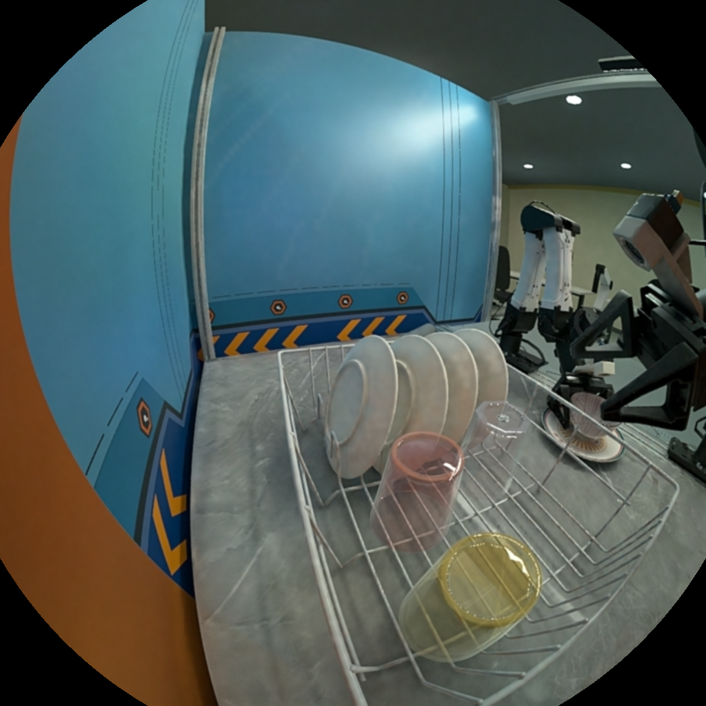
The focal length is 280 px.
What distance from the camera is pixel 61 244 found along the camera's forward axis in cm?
10.5

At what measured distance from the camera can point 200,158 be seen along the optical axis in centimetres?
48.1

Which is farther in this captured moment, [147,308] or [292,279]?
[292,279]

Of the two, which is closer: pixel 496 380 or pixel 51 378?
pixel 51 378

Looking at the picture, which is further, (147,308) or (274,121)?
(274,121)

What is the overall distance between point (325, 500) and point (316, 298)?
57.7 cm

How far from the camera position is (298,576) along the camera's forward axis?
0.205 metres

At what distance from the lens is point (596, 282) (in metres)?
0.860

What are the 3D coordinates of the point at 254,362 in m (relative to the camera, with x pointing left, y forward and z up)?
(0.240, 0.654, -0.023)

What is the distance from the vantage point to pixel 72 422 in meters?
0.113

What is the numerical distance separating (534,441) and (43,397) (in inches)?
22.47

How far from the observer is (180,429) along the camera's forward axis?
38.9cm

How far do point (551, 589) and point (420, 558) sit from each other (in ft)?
0.488

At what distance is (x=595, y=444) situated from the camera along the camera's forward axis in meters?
0.339

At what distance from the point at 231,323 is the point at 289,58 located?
0.788 m

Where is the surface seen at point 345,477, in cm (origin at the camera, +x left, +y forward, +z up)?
(0.8, 30.7, -14.5)

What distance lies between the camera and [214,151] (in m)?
0.509
